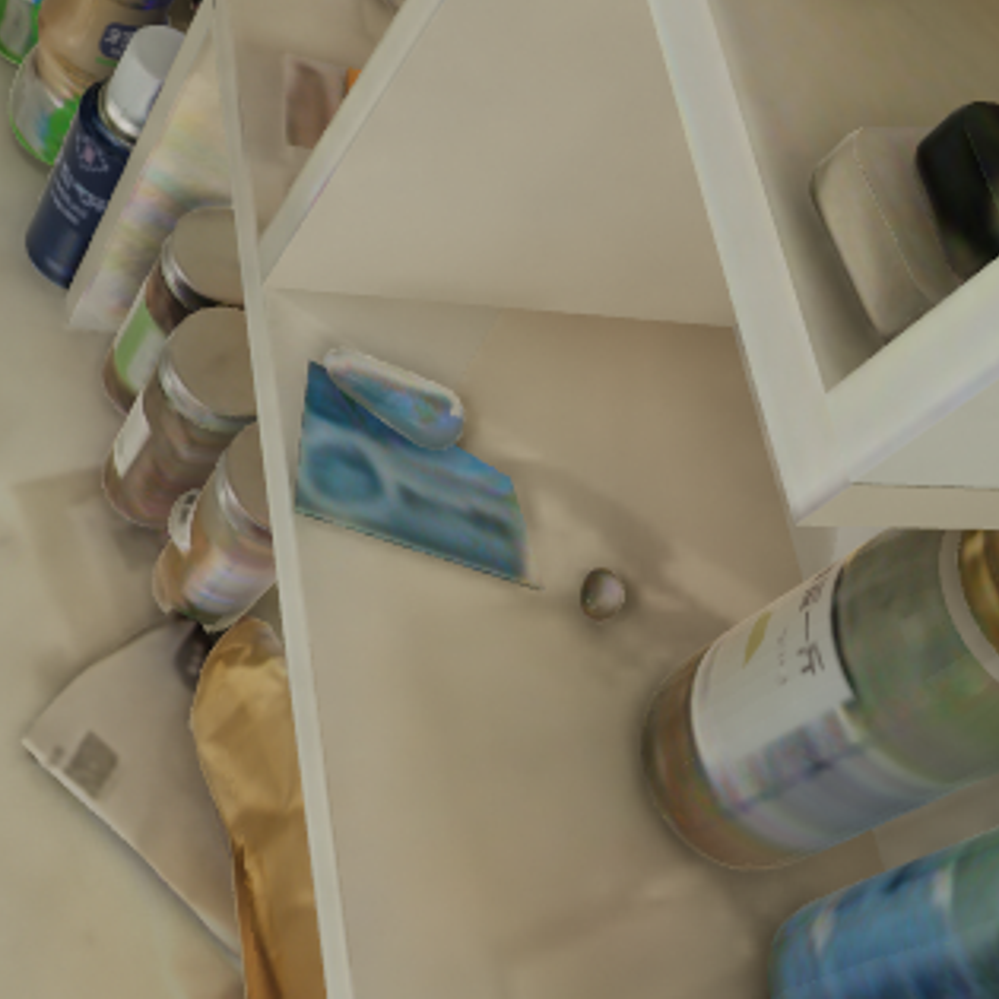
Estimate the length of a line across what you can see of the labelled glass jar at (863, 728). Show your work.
True span: about 6.9 cm
Opposite edges: (780, 599), (915, 808)
Span in pixels = sqrt((915 - 780)^2 + (808 - 599)^2) = 249 px
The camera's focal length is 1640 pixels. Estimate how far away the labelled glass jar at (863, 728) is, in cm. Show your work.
Depth = focal length * true span / span in pixels = 1640 * 6.9 / 249 = 45.4 cm
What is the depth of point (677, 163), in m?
0.547
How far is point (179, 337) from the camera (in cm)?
70.0
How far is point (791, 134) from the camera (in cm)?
33.0
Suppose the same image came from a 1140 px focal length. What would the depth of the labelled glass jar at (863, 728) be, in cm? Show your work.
Depth = focal length * true span / span in pixels = 1140 * 6.9 / 249 = 31.6 cm
